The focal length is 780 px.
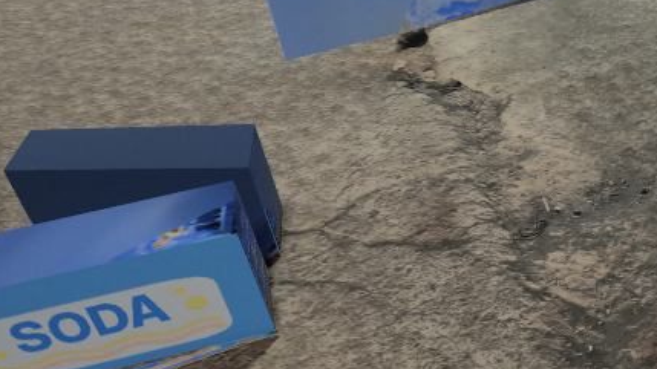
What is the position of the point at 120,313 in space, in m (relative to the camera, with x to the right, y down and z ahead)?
(-0.277, 0.178, 1.176)

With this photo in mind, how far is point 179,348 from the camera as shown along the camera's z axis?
3.972 ft

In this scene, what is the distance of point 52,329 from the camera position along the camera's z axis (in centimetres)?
118.8

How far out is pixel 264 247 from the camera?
4.481 ft

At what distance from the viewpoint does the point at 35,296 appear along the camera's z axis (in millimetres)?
1158

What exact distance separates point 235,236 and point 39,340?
31.7 centimetres

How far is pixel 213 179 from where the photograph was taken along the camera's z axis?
1.320 meters

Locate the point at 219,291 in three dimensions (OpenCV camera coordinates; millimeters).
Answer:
(-144, 150, 1159)

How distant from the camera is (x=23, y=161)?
149.8cm

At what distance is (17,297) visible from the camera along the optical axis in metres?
1.159

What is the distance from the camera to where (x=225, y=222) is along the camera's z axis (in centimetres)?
114.1

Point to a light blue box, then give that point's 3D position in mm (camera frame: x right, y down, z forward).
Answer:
(179, 259), at (-192, 101, 1131)
